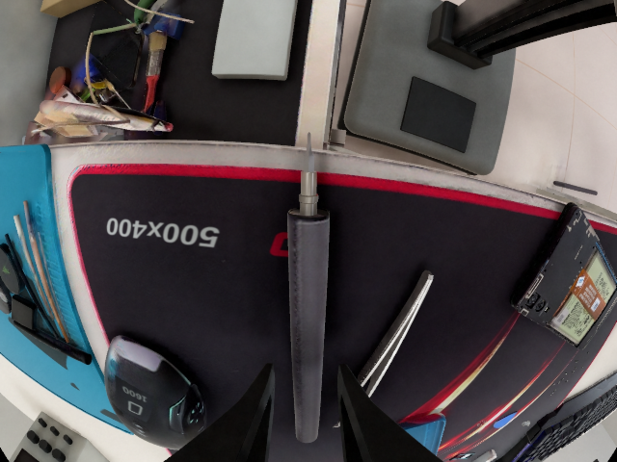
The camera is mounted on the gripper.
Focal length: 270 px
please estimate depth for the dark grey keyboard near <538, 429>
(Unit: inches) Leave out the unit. 7.6
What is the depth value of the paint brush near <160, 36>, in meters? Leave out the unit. 0.191
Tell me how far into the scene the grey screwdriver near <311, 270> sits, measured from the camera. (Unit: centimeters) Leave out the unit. 10.1
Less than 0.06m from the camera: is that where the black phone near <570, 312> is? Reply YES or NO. NO.
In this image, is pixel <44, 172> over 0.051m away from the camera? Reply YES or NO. YES.
